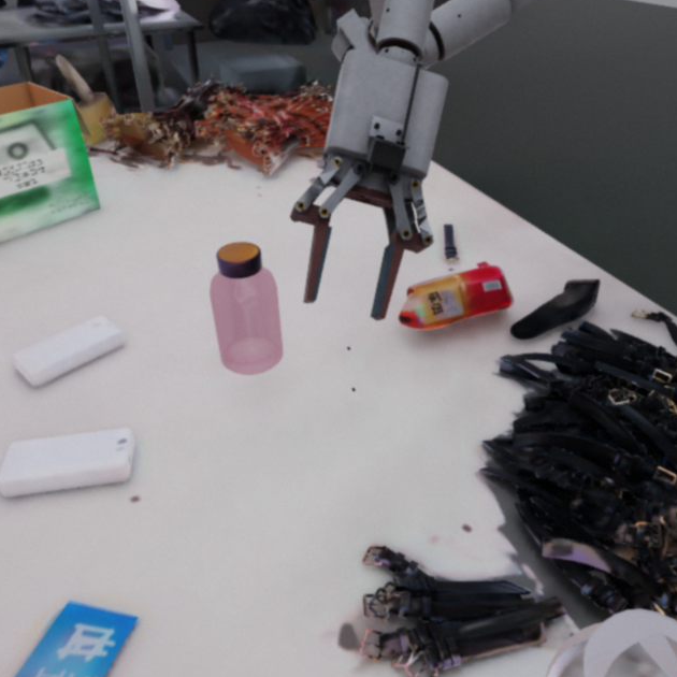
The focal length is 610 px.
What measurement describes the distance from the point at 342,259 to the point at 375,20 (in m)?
0.584

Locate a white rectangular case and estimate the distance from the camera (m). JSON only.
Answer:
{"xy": [68, 349], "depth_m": 0.925}

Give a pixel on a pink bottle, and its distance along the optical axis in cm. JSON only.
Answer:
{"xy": [250, 341], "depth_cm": 86.7}

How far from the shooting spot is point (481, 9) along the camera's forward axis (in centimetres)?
84.4

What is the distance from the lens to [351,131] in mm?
471

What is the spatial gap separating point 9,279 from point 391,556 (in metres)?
0.916

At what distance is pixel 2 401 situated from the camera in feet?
2.874

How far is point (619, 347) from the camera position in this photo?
2.886 ft

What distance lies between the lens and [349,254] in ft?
3.962

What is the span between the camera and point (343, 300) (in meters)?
1.072

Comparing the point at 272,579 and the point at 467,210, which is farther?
the point at 467,210

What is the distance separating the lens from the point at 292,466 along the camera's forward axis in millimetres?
764

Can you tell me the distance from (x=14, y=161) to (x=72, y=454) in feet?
2.511

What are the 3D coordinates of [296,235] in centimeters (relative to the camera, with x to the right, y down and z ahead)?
(-8.9, -21.5, 127.7)

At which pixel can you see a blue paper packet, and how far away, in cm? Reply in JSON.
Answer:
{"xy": [65, 649], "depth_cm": 57.9}

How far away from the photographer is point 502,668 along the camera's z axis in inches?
22.11

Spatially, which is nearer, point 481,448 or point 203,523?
point 203,523

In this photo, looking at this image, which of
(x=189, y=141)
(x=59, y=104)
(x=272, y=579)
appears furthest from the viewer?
(x=189, y=141)

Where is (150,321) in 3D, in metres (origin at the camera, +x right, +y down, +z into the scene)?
(-0.317, -0.028, 1.031)

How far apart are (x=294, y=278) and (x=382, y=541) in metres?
0.584
